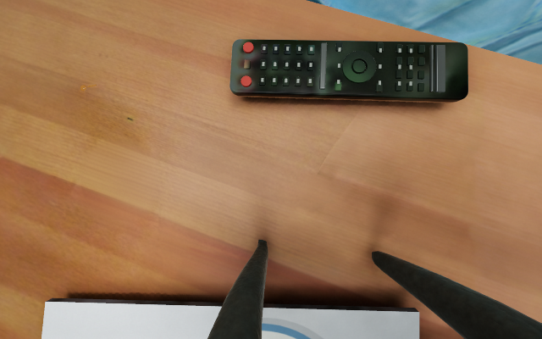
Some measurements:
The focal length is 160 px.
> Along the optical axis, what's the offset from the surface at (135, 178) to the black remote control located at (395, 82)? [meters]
-0.02
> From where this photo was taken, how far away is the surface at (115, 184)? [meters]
0.14
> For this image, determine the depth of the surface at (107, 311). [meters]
0.12
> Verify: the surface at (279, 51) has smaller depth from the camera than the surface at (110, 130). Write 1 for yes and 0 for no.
1
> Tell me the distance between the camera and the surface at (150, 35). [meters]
0.15
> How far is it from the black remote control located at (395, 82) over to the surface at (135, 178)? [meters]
0.22
